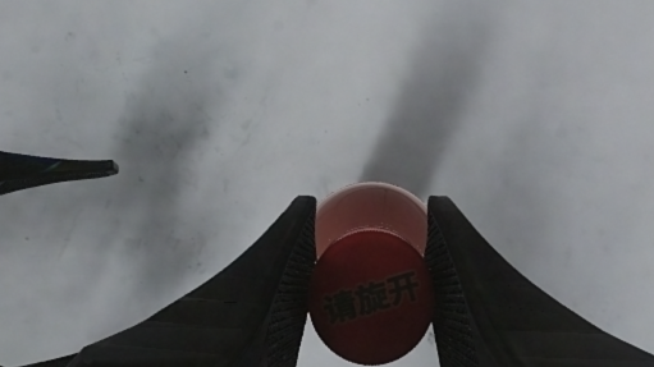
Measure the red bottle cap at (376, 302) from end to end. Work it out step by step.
Physical size: about 2.9 cm
Edges: (324, 250), (417, 343)
Size in the image = sqrt((417 - 324)^2 + (343 - 250)^2) = 132 px
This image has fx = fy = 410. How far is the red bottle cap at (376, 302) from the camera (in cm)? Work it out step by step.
Distance = focal length * physical size / size in the image = 410 * 2.9 / 132 = 9.0 cm
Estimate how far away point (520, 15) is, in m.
0.404
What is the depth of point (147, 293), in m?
0.374
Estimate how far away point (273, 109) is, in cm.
39.6
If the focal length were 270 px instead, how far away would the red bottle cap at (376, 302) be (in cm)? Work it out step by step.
Distance = focal length * physical size / size in the image = 270 * 2.9 / 132 = 5.9 cm
